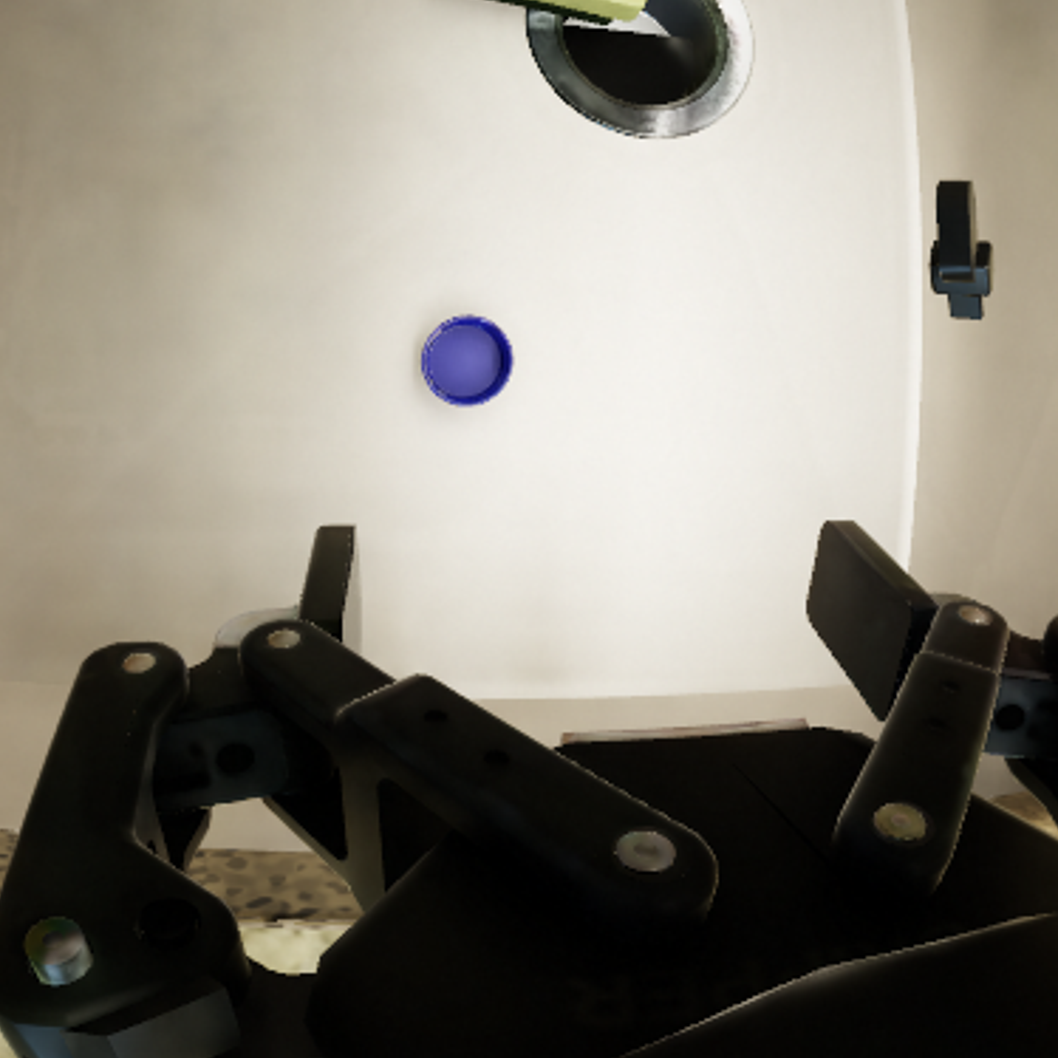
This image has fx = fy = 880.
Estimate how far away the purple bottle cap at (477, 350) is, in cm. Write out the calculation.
Physical span ≈ 3.1 cm
Opposite edges: (435, 393), (500, 328)
Span in the image = sqrt((500 - 435)^2 + (393 - 328)^2) = 92 px
Depth = focal length * physical span / span in the image = 880 * 3.1 / 92 = 29.7 cm
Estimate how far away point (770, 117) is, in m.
0.296
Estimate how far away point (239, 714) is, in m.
0.105
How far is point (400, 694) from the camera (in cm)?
9.2
